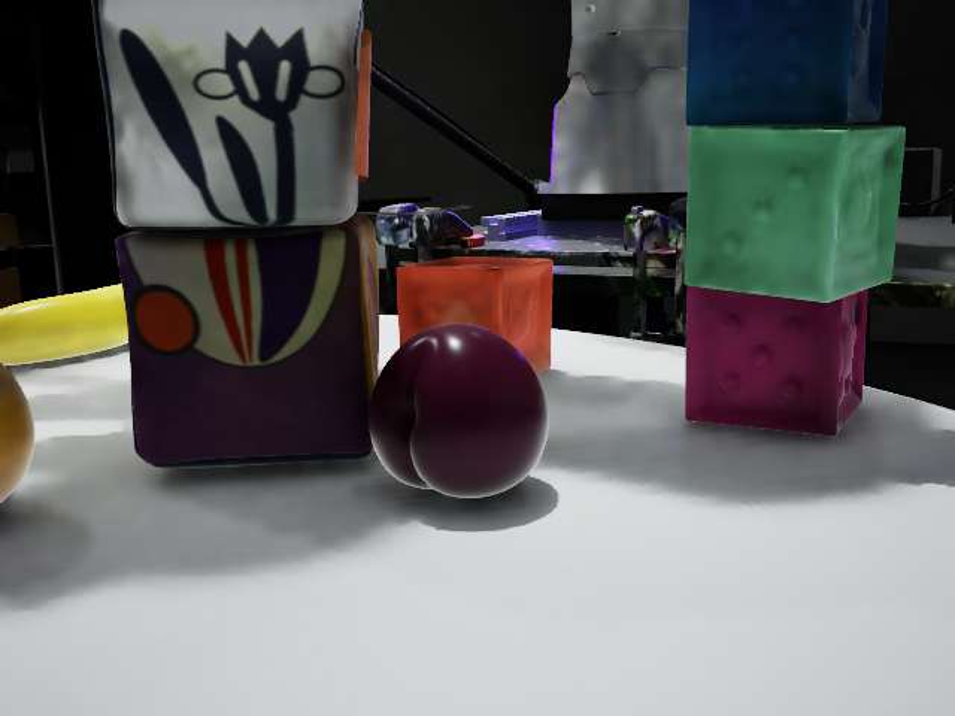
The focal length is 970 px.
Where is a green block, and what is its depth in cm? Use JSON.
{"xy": [749, 239], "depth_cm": 32.9}
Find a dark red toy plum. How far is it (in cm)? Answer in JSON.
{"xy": [457, 384], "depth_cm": 26.7}
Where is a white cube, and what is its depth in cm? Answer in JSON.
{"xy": [238, 114], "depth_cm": 29.3}
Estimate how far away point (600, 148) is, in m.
0.850
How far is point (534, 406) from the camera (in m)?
0.277
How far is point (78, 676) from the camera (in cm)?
19.2
